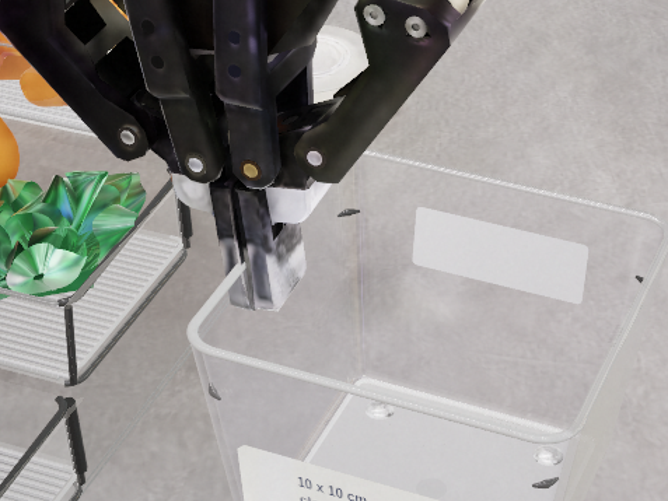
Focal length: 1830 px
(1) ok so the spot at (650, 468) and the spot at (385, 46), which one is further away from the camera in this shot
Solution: spot at (650, 468)
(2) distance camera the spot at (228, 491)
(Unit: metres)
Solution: 0.556
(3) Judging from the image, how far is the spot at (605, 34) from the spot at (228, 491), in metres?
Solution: 0.313
